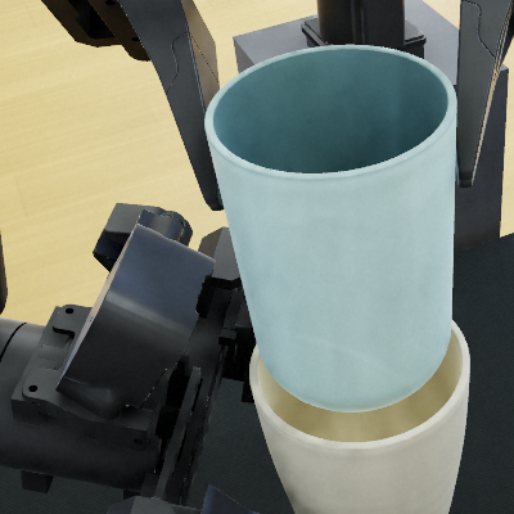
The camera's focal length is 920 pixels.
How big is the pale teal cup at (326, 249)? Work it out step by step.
Physical size: about 11.4 cm
Edges: (323, 408), (332, 45)
Size in pixels = sqrt((332 - 323)^2 + (408 - 45)^2) = 363 px
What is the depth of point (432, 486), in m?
0.325
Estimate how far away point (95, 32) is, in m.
0.321
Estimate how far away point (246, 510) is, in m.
0.322
